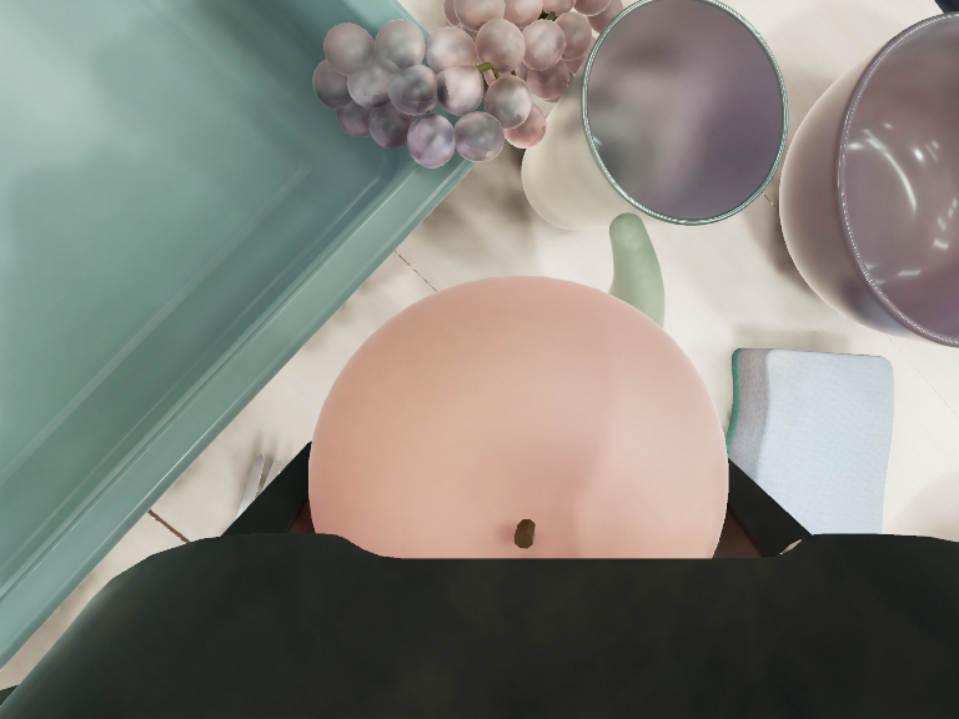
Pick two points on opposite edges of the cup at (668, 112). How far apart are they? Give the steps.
Actual size ≈ 8.2 cm
Endpoints: (548, 116), (787, 109)
Size in pixels = √((787 - 548)² + (116 - 109)²) = 239 px
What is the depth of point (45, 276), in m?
0.28
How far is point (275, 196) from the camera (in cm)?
30.1
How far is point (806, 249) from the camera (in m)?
0.32
